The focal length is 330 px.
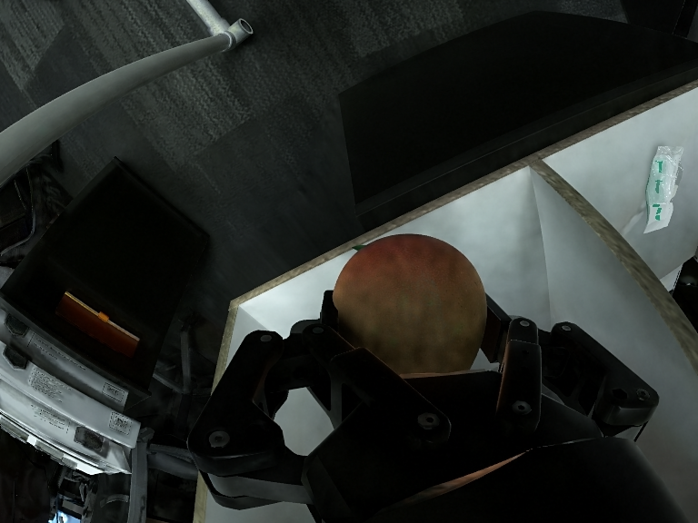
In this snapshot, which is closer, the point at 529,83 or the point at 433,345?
the point at 433,345

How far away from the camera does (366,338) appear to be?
12.5cm

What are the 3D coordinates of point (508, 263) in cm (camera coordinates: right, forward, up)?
(15.3, 28.9, -0.2)

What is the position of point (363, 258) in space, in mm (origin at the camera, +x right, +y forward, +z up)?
(6, 136, 1)

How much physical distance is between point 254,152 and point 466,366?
693 mm

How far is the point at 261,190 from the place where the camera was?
762mm

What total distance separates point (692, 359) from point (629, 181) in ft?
0.741

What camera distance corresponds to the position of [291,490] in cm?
6.4

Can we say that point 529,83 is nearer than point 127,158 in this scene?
Yes

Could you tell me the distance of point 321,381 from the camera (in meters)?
0.117

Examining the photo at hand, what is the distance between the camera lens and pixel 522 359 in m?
0.089

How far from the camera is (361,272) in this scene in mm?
132

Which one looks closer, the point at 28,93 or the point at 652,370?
the point at 652,370

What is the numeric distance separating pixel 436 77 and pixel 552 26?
0.249m

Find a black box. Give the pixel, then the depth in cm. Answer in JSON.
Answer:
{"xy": [74, 301], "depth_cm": 45.3}

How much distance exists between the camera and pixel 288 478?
6.5 centimetres

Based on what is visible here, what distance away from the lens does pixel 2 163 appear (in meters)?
0.121

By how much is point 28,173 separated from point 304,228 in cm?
83.4
